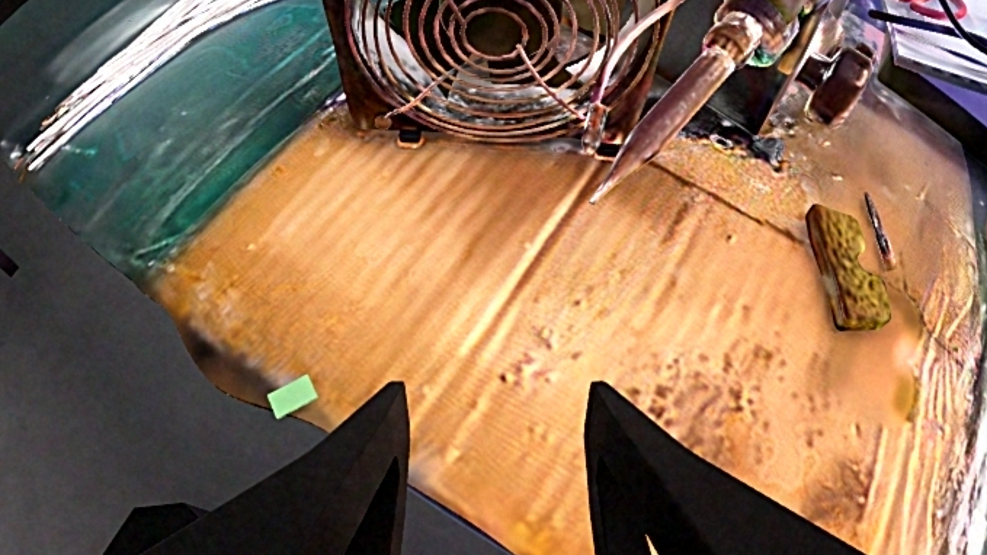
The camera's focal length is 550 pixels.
[request] Tell me how far the end effector's fingertips are from the small olive green sponge. Report lengths in cm.
[reply] 18.0 cm
[request] Does aligning the hand with the surface at column 964, row 331 involve moving right?
[reply] yep
[request] The surface at column 117, row 95, left of the hand or right of it?
[reply] left
[request] how far forward must the claw go to be level with the surface at column 117, row 95
Report lengths in cm.
[reply] 23.0 cm
[request] In the approach direction, what's the distance between the fingertips and the surface at column 964, row 331? Report lengths in cm.
[reply] 8.9 cm
